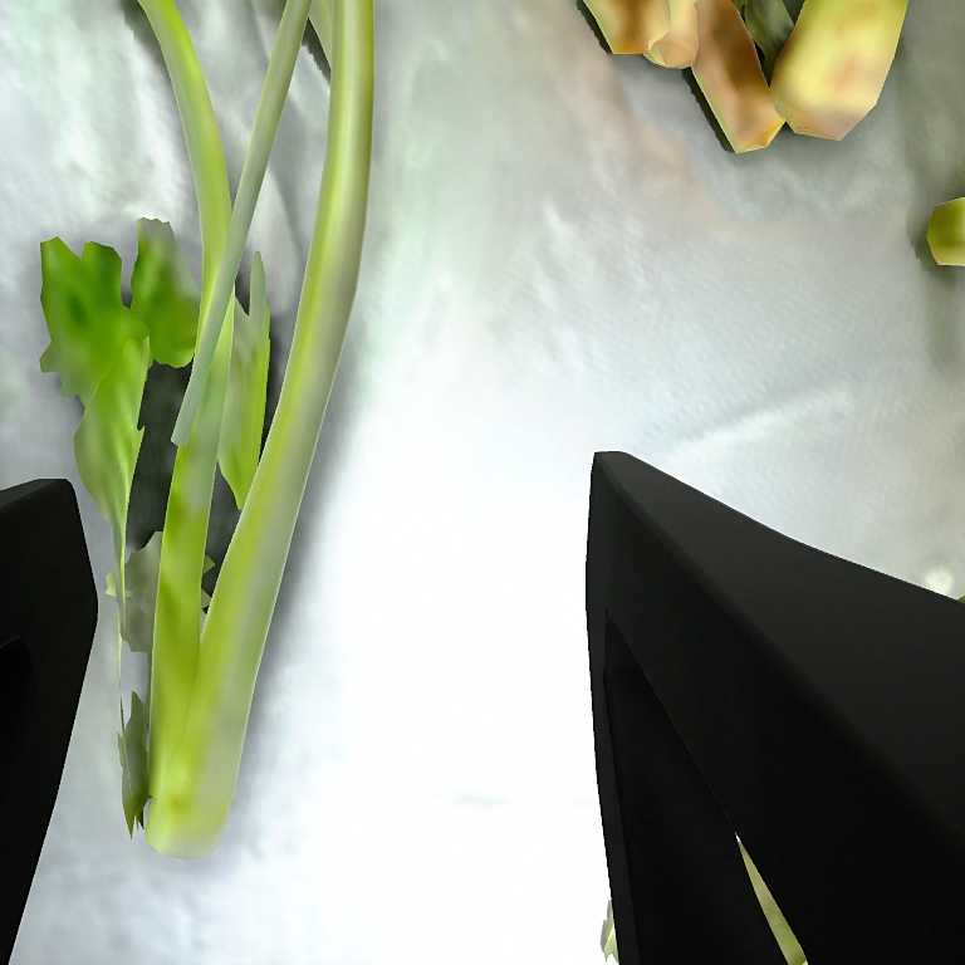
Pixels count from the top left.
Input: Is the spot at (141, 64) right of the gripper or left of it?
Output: The spot at (141, 64)? left.
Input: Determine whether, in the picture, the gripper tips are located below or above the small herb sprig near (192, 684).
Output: The gripper tips appear above the small herb sprig near (192, 684) in the picture.
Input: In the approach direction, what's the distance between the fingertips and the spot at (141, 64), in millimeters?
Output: Roughly 73 mm ahead of the tips.
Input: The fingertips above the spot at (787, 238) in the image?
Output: No.
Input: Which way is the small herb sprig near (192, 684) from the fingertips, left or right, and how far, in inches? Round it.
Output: From here, 1 in to the left.
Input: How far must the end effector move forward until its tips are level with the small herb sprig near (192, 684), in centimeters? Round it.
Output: The small herb sprig near (192, 684): 3 cm.
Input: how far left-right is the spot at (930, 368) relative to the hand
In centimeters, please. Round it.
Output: Close to 8 cm to the right.
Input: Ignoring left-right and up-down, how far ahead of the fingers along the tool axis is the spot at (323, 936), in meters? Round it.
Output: I'd say 0.02 m.
